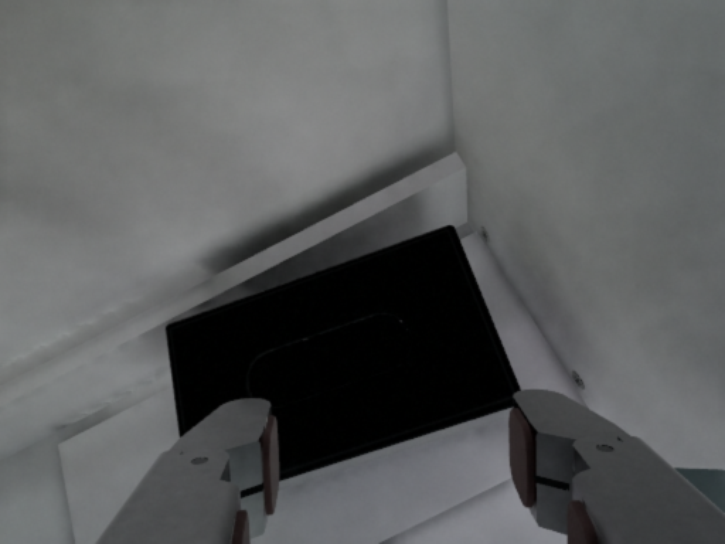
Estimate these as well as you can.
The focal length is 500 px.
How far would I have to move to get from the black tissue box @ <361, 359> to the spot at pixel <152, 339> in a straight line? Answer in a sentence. It's about 16.2 centimeters.
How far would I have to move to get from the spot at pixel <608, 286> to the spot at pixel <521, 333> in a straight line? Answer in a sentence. It's about 16.3 centimeters.
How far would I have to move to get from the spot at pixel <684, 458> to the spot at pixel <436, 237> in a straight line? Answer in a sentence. It's about 17.6 centimeters.
